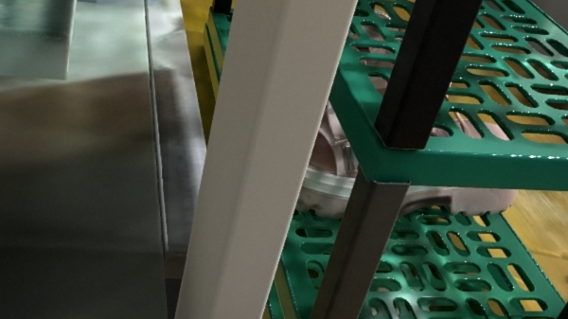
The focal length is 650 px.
depth to point column 456, row 132	15.9 inches
point column 348, row 315 depth estimate	17.8 inches
farther target (point column 450, row 1, point column 456, row 279)	Point column 456, row 279
measured depth of point column 470, row 157	15.3 inches
point column 540, row 191 z distance from camera	33.8 inches
